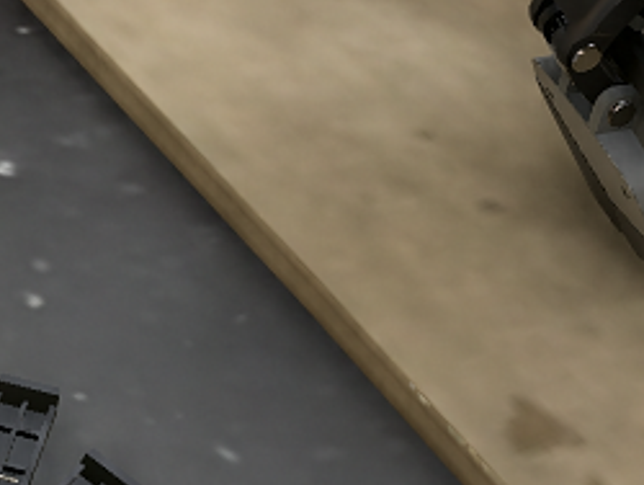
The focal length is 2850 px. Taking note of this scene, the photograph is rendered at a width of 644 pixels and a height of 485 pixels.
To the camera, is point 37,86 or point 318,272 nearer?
point 318,272

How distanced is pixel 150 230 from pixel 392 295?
0.067 m

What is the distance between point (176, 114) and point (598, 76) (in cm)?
11.8

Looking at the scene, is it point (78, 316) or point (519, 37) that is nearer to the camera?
point (78, 316)

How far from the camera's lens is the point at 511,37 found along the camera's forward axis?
0.802 meters

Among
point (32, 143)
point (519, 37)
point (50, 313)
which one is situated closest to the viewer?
point (50, 313)

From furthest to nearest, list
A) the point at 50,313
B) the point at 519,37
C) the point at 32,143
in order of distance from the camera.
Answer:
1. the point at 519,37
2. the point at 32,143
3. the point at 50,313

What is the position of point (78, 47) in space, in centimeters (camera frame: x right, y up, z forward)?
(-6.6, 5.3, 77.4)

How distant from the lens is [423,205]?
0.738 m

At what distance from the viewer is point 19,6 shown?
79.3 centimetres

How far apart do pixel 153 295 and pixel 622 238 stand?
0.410 ft

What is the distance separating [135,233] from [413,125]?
8.5 cm

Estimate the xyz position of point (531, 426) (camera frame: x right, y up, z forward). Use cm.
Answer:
(5.0, -4.4, 68.2)

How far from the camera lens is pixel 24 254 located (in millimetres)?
716

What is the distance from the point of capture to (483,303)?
713mm

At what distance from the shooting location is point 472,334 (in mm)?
703

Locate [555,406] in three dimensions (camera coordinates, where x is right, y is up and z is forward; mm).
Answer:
(56, -40, 689)

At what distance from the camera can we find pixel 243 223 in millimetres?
730

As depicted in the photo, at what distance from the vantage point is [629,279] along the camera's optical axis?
73.0cm

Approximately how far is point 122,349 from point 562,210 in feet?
0.418

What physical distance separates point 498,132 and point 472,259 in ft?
0.180

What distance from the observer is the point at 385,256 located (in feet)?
2.360
